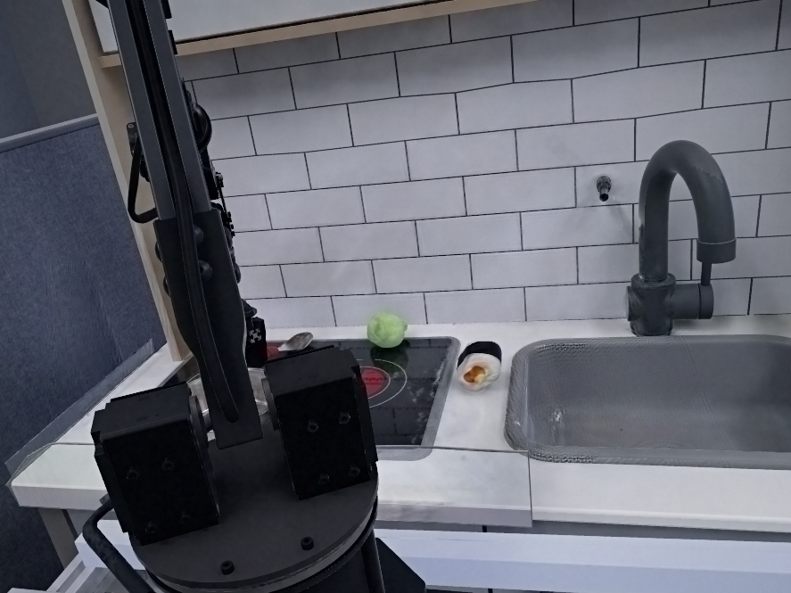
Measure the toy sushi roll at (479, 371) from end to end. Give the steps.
Real span ≈ 4.2 cm
Opposite edges: (479, 339), (479, 390)
Apparent span = 390 − 339 = 51 px
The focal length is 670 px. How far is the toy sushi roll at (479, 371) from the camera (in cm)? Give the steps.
Distance from the camera = focal length × real span ÷ apparent span = 670 × 4.2 ÷ 51 = 55.2 cm
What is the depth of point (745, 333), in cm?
58.2
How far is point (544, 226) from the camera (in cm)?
61.8
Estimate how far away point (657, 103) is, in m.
0.551
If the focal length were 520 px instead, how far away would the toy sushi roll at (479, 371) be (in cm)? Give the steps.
Distance from the camera = focal length × real span ÷ apparent span = 520 × 4.2 ÷ 51 = 42.8 cm
